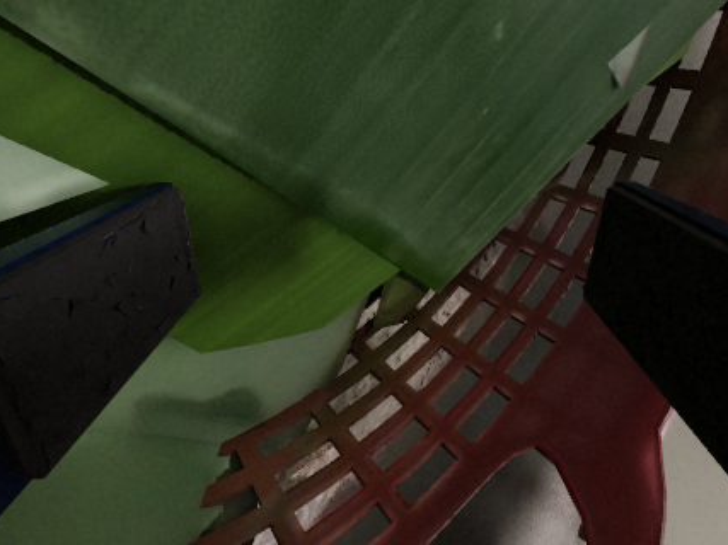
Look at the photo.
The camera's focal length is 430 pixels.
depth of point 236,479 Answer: Estimated at 13.8cm.
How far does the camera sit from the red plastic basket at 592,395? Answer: 15.8cm from the camera.
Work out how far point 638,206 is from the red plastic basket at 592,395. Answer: About 11.0cm.
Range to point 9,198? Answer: Roughly 7.5cm from the viewpoint.
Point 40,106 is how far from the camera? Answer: I'd estimate 7.2cm.
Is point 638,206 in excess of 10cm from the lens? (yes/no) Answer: No.
